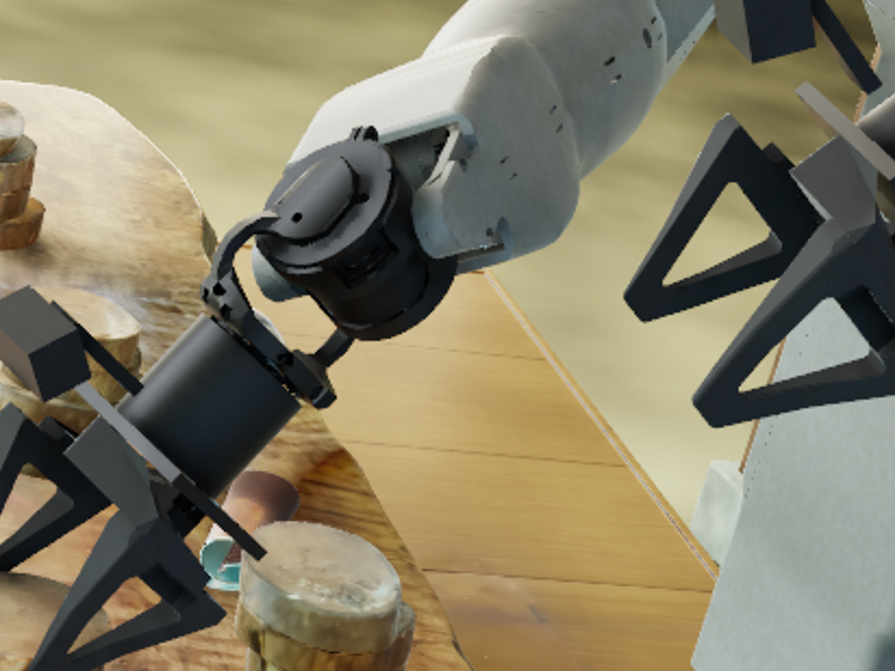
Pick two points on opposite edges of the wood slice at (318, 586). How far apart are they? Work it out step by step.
Real size: about 7.3 cm
Edges: (239, 575), (401, 598)
Size in the image = sqrt((401 - 239)^2 + (598 - 575)^2) = 164 px
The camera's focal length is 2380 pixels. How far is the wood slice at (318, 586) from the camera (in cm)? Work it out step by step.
Distance = focal length * real size / size in the image = 2380 * 7.3 / 164 = 105.9 cm
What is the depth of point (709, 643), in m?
1.430
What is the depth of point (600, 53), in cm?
112.2
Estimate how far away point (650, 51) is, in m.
1.171
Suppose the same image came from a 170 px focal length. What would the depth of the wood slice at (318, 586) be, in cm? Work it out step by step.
Distance = focal length * real size / size in the image = 170 * 7.3 / 164 = 7.6 cm
